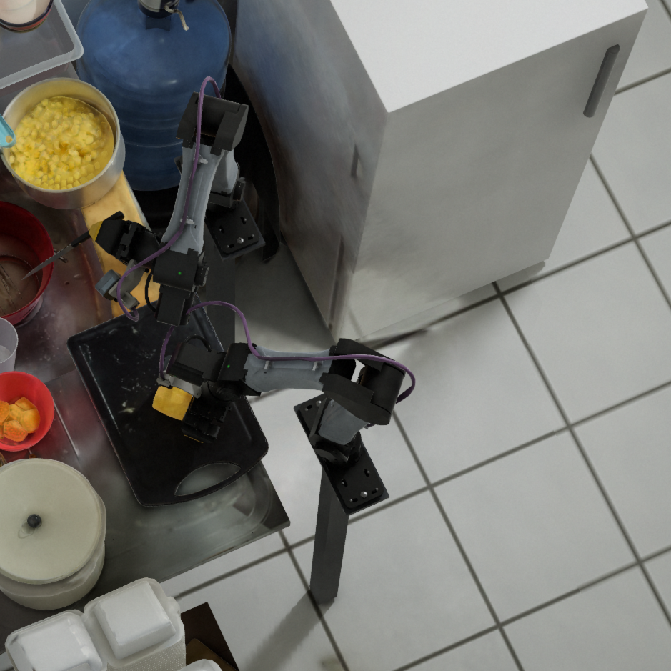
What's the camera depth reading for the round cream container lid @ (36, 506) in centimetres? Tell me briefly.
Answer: That's 422 cm.
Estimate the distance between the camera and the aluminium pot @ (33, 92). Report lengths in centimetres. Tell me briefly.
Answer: 461 cm or so.
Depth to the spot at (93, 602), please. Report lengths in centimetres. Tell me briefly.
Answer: Estimated at 423 cm.
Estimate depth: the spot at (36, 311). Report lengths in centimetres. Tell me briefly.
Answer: Somewhere near 469 cm.
